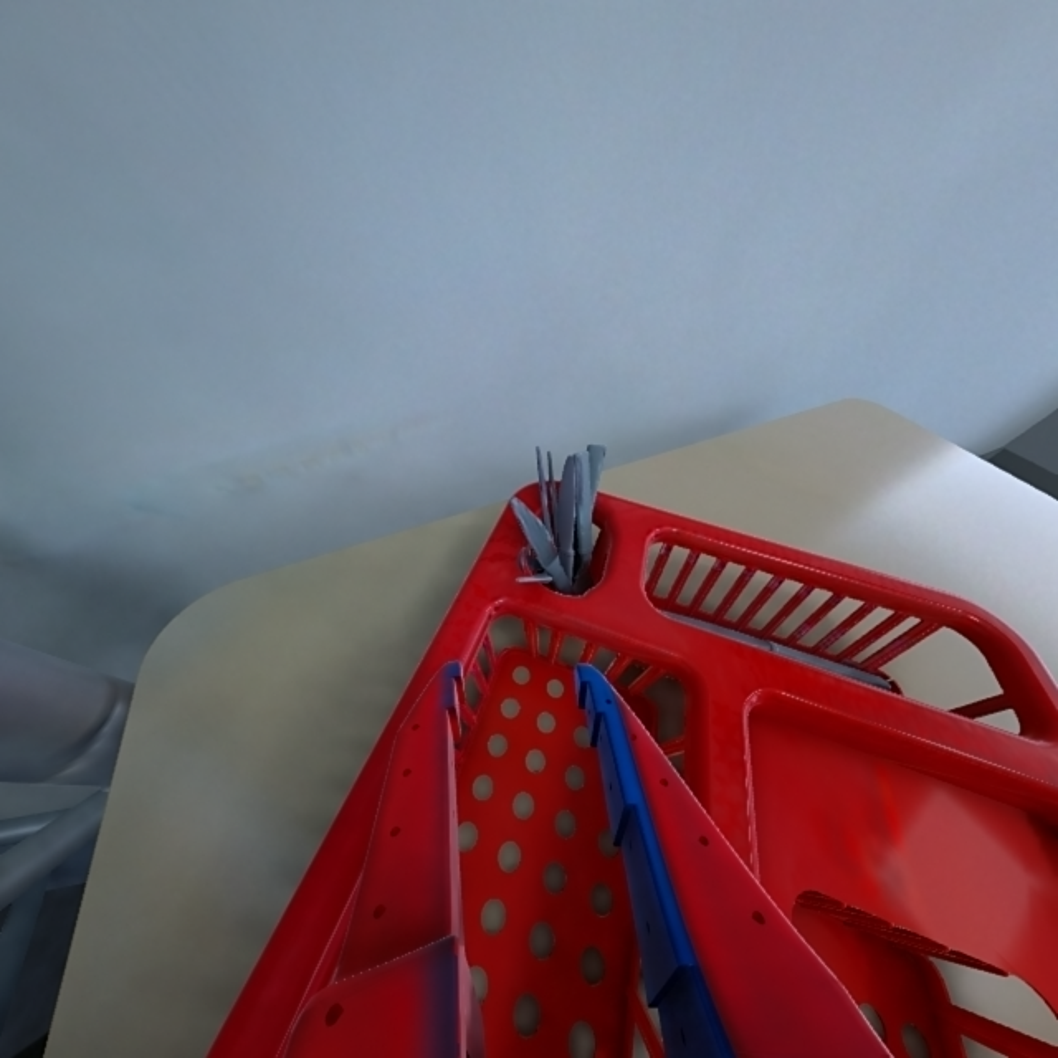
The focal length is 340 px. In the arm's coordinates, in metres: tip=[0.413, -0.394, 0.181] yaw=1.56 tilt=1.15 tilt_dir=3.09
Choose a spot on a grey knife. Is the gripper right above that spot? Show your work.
Grey knife: at (534, 526)
Going straight down, the gripper lands at: (507, 725)
Gap right in the image ≈ 0.008 m
Gap up in the image ≈ 0.074 m
Image right, in the arm's axes = (cos(yaw), sin(yaw)) = (cos(1.56), sin(1.56)) = (0.011, 1.000)
Image up, in the arm's axes = (-sin(yaw), cos(yaw)) = (-1.000, 0.011)
Move = gap right * image right + gap up * image up = 0.008 * (0.011, 1.000) + 0.074 * (-1.000, 0.011) = (-0.074, 0.009) m
Goal = tip + move = (0.413, -0.394) + (-0.074, 0.009) = (0.339, -0.385) m
Distance to move = sqrt((-0.074)^2 + 0.009^2) = 0.075 m
Lined up (within 0.02 m)? 0.075 >= 0.02, so no
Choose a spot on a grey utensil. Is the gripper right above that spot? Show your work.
Grey utensil: at (581, 509)
Going straight down, the gripper lands at: (507, 725)
Gap right in the image ≈ 0.035 m
Gap up in the image ≈ 0.095 m
Image right, in the arm's axes = (cos(yaw), sin(yaw)) = (cos(1.56), sin(1.56)) = (0.011, 1.000)
Image up, in the arm's axes = (-sin(yaw), cos(yaw)) = (-1.000, 0.011)
Move = gap right * image right + gap up * image up = 0.035 * (0.011, 1.000) + 0.095 * (-1.000, 0.011) = (-0.095, 0.036) m
Goal = tip + move = (0.413, -0.394) + (-0.095, 0.036) = (0.318, -0.358) m
Distance to move = sqrt((-0.095)^2 + 0.036^2) = 0.102 m
Lined up (within 0.02 m)? 0.102 >= 0.02, so no
